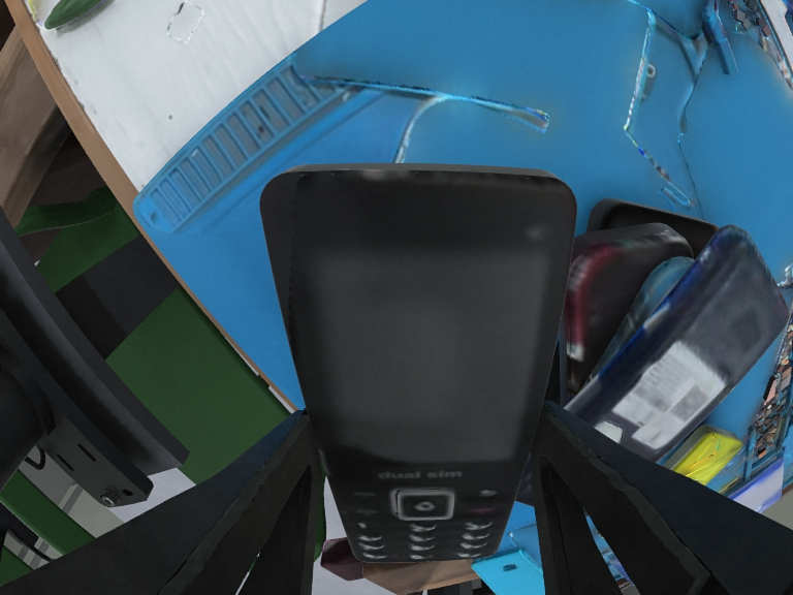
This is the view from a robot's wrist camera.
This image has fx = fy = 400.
### Must the end effector translate rightward to align with the opened black phone located at 711,338?
Yes

### Tell me how far into the scene the opened black phone located at 711,338 sits, measured from the camera. Round it.
That's 11 cm.

### How much higher or lower than the tool line is the opened black phone located at 711,338, as seen by the wrist camera? Round it.
Moving 1 cm up aligns it.

